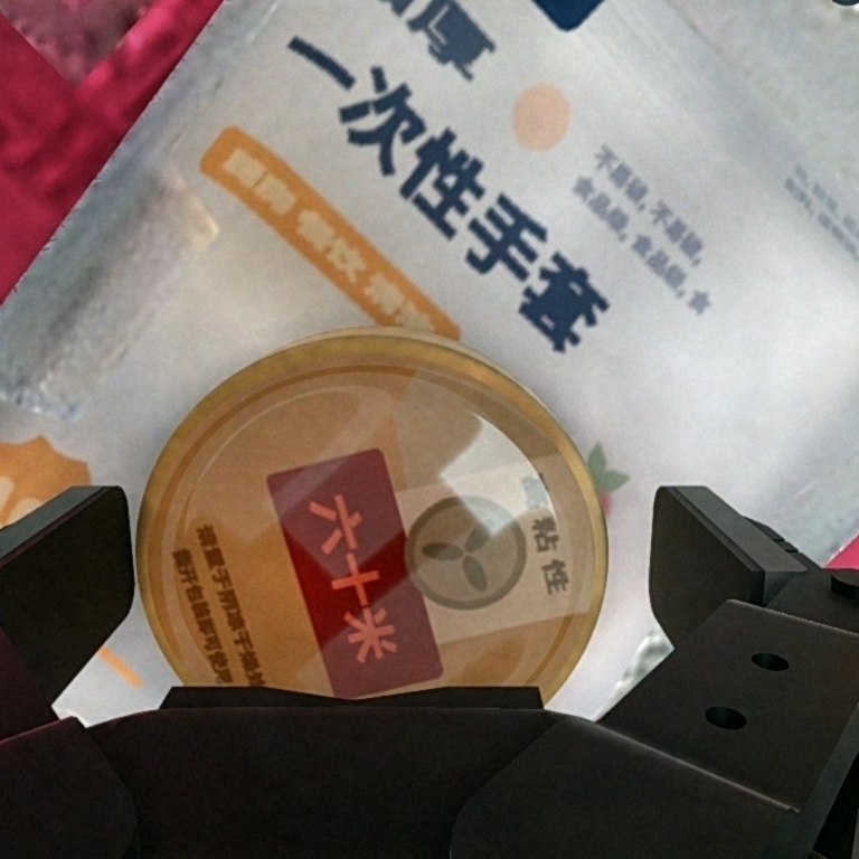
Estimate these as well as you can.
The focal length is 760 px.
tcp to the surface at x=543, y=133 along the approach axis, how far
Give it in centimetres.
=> roughly 1.8 centimetres
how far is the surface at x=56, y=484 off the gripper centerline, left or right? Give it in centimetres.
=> left: 6.6 centimetres
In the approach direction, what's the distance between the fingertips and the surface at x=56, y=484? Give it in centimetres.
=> roughly 1.8 centimetres
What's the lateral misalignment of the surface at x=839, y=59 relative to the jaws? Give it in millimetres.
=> right: 83 millimetres
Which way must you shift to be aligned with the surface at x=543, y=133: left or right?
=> right
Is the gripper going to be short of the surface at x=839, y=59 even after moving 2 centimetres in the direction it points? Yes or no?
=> yes
